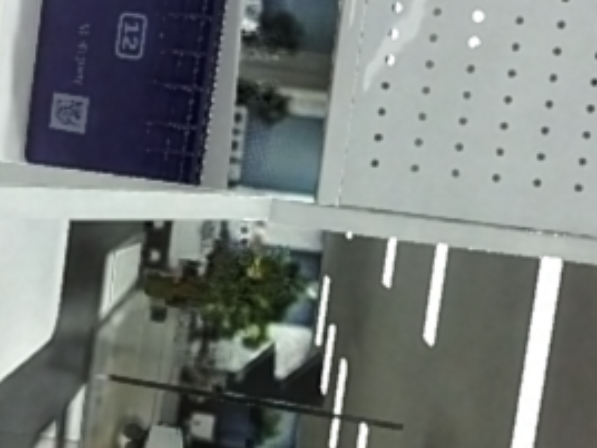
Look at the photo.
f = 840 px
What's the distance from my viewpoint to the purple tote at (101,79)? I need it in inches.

about 53.4in

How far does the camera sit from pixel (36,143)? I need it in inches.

about 53.8in

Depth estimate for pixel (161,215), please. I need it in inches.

about 17.1in

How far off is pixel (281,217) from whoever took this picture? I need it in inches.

about 20.7in

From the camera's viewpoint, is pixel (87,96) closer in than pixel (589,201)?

no

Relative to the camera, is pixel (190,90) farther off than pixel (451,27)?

yes

